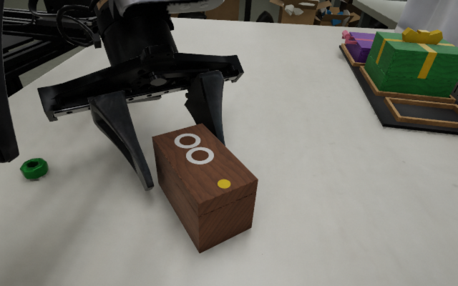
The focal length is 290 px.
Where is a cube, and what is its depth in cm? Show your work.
Pixel: (414, 62)
Opposite edges: (412, 77), (417, 31)
Size in pixels = √((417 − 412)² + (77 − 31)²) = 46 px
Physical size ≈ 6.3 cm
Distance from the camera = focal length × physical size / size in pixels = 290 × 6.3 / 46 = 39.7 cm
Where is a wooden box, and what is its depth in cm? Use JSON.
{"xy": [208, 181], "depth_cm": 17.5}
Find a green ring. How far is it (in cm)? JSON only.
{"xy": [33, 171], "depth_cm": 23.1}
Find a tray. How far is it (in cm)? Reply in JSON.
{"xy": [414, 117], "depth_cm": 33.1}
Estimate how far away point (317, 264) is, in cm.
18.6
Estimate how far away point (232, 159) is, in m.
0.194
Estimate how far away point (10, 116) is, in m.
0.098
